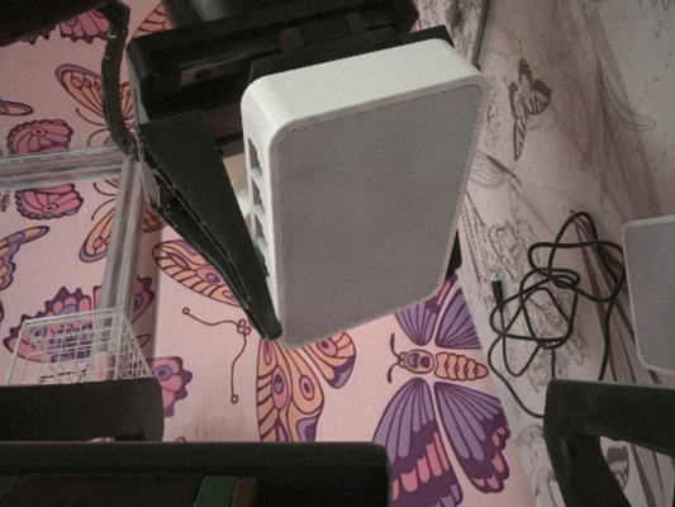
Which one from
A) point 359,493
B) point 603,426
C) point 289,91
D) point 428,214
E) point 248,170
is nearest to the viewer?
point 359,493

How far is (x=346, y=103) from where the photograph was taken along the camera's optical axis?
0.537 feet

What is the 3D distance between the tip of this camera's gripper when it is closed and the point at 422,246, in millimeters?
82

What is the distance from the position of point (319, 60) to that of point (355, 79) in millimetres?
47

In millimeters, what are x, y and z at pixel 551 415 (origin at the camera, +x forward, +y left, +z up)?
(149, -50, -37)

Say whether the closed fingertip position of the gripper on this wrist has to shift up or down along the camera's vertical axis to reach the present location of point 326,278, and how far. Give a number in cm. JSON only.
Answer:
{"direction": "up", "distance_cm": 2.9}

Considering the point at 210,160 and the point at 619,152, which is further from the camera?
the point at 619,152

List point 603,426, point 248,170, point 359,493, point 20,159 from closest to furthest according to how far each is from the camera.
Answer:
point 359,493 → point 603,426 → point 248,170 → point 20,159

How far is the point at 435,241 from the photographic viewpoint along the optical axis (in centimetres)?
22.2

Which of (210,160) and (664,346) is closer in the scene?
(210,160)

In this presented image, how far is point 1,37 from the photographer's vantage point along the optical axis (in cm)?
25.8

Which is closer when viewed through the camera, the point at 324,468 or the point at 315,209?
the point at 324,468

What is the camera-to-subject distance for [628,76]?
0.32m

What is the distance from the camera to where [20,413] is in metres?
0.09

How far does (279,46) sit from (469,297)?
524 millimetres

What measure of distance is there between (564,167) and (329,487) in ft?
1.25

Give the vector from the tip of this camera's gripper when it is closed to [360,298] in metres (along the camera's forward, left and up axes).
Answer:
(0.072, -0.004, 0.021)

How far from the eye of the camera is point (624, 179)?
1.097 ft

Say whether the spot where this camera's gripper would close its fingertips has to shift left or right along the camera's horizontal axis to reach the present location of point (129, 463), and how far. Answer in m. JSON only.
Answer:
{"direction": "left", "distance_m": 0.025}

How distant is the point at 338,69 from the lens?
0.571ft

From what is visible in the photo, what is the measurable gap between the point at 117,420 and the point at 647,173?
0.908ft

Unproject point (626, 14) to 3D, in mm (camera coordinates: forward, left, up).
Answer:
(313, -140, 116)

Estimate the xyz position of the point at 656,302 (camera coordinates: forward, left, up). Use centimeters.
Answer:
(27.5, -13.6, -2.1)

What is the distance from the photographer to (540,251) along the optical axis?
47.0 centimetres

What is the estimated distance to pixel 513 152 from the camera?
500 mm

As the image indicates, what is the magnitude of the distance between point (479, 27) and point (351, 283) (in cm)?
37.7

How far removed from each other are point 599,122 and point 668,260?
11.9cm
